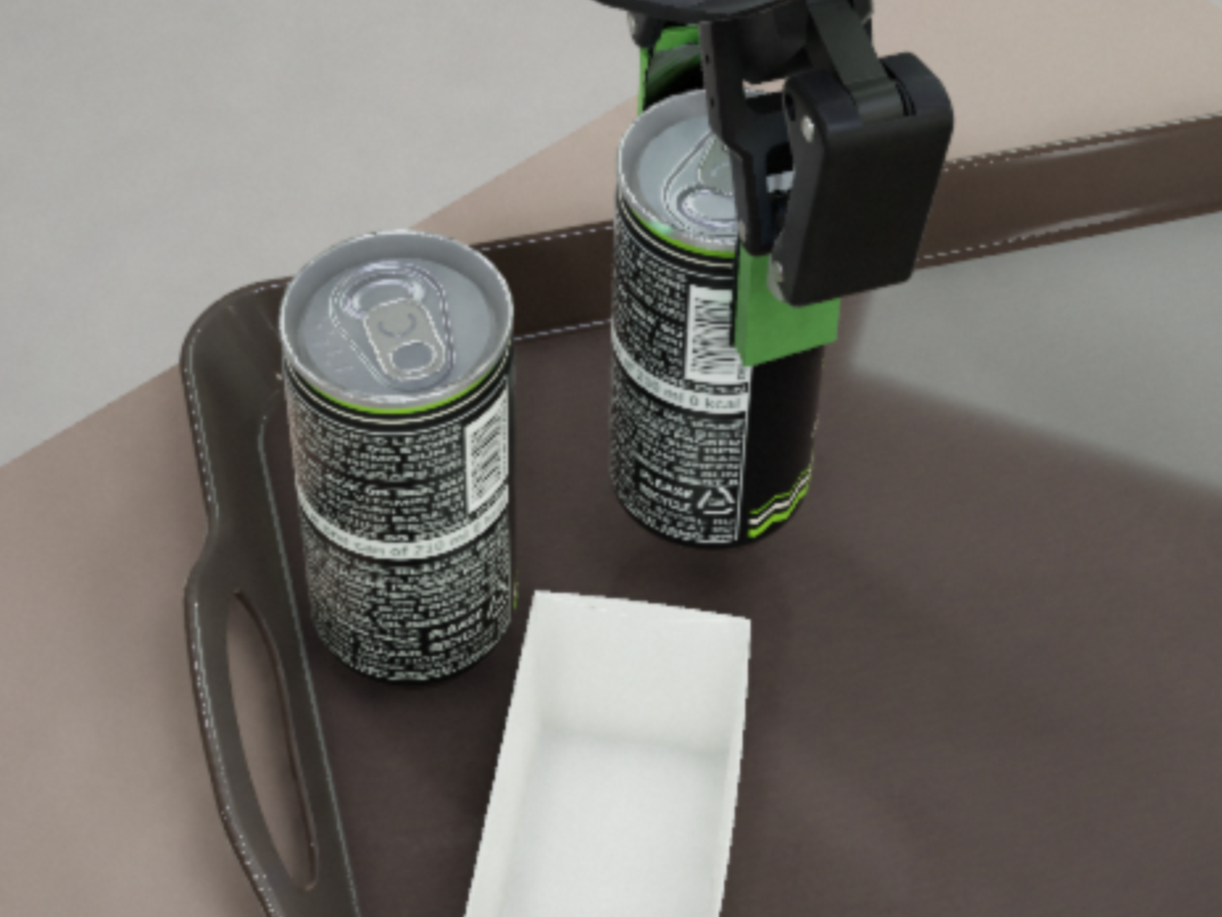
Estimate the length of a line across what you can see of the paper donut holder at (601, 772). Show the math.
Physical size ≈ 5.4 cm
Opposite edges: (501, 758), (736, 791)
Size in pixels = √((736 − 501)² + (791 − 758)²) = 237 px
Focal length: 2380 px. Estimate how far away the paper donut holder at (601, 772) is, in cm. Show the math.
Depth = focal length × physical size ÷ size in pixels = 2380 × 5.4 ÷ 237 = 54.2 cm
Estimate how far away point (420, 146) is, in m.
2.02
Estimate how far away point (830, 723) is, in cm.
60.2
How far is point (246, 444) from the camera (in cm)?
64.9
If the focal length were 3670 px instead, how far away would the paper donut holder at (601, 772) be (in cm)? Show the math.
Depth = focal length × physical size ÷ size in pixels = 3670 × 5.4 ÷ 237 = 83.6 cm
